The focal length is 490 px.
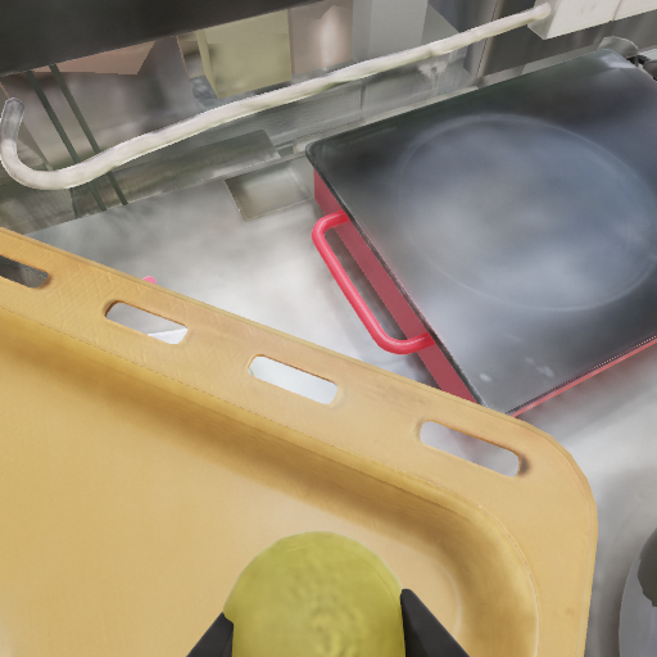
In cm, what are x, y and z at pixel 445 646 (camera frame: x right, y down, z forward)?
(1.8, 4.9, 7.6)

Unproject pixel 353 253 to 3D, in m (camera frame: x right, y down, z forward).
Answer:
(0.021, -0.064, 0.414)

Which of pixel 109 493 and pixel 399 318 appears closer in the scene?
pixel 109 493

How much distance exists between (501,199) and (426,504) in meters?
0.28

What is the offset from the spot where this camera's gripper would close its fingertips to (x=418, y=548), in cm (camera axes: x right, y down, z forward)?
(3.5, 1.9, 7.6)

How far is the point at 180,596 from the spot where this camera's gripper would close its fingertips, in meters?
0.09

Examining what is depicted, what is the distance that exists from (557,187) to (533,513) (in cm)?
30.6

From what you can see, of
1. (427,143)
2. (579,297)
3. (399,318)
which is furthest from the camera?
(427,143)

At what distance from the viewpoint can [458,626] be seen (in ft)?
0.54

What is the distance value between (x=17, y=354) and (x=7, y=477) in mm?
53

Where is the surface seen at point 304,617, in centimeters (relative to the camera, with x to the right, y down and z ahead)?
(-0.4, 5.2, 8.7)

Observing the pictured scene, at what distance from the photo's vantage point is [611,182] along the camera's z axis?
390 mm

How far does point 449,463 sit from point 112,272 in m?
0.16

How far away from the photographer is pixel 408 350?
1.079 ft

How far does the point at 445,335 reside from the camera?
1.040 ft

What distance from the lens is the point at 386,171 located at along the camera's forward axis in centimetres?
39.6

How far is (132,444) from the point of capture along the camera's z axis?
0.20 m

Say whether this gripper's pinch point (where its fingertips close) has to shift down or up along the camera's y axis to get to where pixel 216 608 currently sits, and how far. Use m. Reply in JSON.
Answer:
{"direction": "down", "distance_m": 0.036}

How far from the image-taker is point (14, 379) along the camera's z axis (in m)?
0.21

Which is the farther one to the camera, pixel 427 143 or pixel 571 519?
pixel 427 143

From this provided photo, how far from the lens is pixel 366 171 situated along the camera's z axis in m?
0.40

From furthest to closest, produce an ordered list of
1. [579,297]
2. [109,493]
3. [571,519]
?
1. [579,297]
2. [109,493]
3. [571,519]

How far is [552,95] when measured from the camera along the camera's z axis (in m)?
0.45

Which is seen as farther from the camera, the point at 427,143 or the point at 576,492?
the point at 427,143

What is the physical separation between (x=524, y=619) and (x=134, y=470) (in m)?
0.15

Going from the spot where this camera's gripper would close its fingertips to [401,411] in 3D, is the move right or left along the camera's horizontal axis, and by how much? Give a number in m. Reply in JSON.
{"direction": "right", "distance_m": 0.029}
